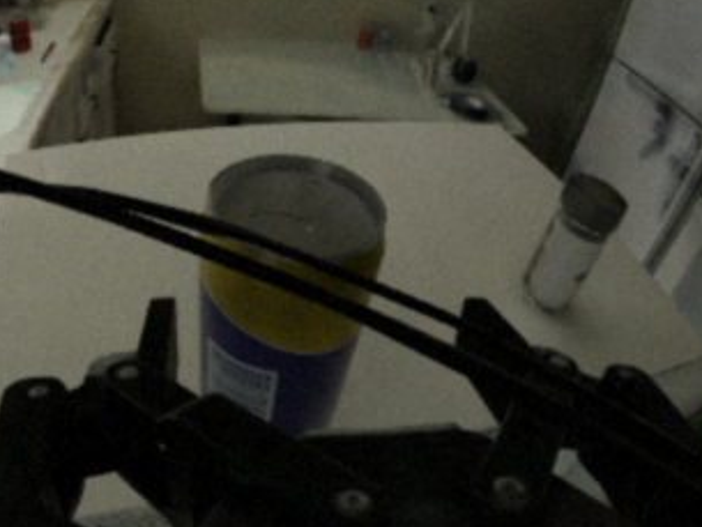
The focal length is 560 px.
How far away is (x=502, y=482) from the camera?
0.272 ft

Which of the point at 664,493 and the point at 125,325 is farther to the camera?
the point at 125,325

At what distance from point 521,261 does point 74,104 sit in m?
1.48

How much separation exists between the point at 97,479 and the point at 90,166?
0.926 ft

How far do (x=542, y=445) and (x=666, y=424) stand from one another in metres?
0.04

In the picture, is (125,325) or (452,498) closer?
(452,498)

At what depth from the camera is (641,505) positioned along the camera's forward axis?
11.3 cm

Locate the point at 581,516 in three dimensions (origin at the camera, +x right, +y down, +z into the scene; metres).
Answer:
(0.042, 0.042, 0.086)

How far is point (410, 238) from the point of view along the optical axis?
0.41 metres

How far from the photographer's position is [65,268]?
32.6 centimetres

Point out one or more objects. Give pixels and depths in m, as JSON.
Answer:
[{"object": "cylindrical container", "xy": [562, 281], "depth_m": 0.363}]

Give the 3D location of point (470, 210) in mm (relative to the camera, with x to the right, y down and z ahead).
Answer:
(100, -45, 464)

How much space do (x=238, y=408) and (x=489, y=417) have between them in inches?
9.36

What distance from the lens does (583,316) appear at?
390 millimetres

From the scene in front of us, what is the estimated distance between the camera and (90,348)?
282 millimetres

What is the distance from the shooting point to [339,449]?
0.317 feet

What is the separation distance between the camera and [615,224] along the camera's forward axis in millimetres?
333
